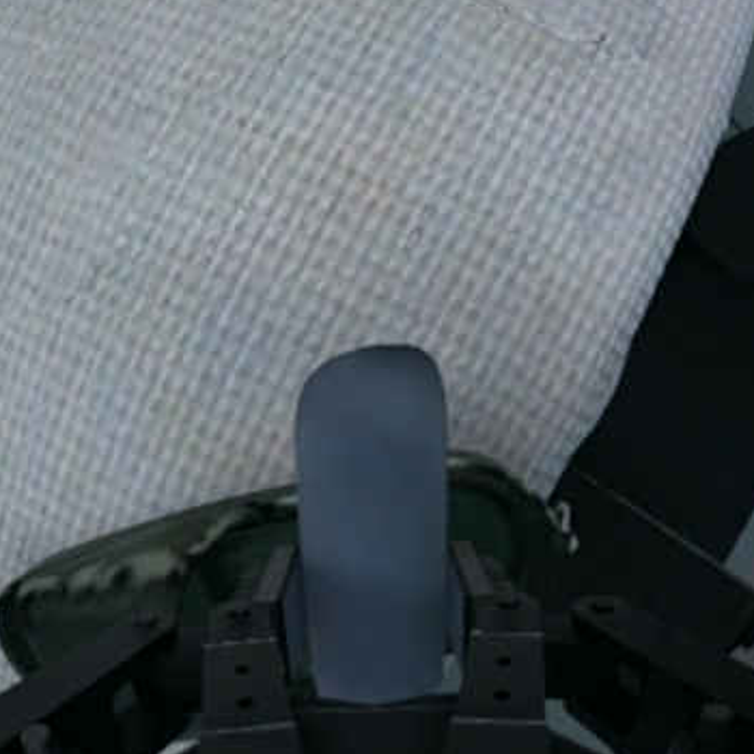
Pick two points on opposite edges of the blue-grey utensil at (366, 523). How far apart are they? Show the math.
Physical size ~ 3.8 cm
Edge pixels: (299, 523), (447, 523)
Apparent size = 447 - 299 = 148 px
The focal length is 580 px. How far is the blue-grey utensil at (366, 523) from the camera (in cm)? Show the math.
Distance from the camera = focal length * physical size / apparent size = 580 * 3.8 / 148 = 14.9 cm
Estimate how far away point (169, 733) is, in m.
0.097
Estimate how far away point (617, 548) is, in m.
0.463
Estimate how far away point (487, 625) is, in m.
0.102
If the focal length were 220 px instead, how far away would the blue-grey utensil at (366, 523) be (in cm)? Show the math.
Distance from the camera = focal length * physical size / apparent size = 220 * 3.8 / 148 = 5.6 cm
